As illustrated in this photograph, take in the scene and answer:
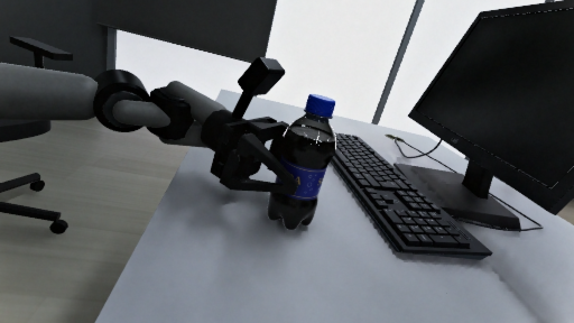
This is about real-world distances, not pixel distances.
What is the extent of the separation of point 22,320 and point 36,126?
0.623 metres

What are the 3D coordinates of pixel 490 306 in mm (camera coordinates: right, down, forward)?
(217, 155, 321)

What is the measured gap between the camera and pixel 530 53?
19.50 inches

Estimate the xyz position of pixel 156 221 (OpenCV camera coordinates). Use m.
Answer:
(-0.136, 0.062, 0.312)

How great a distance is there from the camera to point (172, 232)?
0.993 feet

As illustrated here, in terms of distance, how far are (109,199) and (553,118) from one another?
1.705m

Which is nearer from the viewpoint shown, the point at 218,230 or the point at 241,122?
the point at 218,230

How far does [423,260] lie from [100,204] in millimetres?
1543

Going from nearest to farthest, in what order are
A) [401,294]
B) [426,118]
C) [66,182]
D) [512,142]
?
[401,294] < [512,142] < [426,118] < [66,182]

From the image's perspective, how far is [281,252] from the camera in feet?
1.039

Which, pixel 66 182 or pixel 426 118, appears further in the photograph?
pixel 66 182

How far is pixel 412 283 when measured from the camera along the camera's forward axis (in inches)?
12.77

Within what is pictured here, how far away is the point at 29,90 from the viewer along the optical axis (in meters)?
0.305

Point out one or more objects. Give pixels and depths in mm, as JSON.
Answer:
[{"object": "dark soda bottle", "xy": [302, 138], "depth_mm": 313}, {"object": "black keyboard", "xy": [416, 229], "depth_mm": 395}]

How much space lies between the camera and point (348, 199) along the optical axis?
476 mm

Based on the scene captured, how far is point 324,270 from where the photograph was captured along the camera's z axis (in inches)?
12.11

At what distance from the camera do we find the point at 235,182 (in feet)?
1.103

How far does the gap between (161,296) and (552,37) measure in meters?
0.637
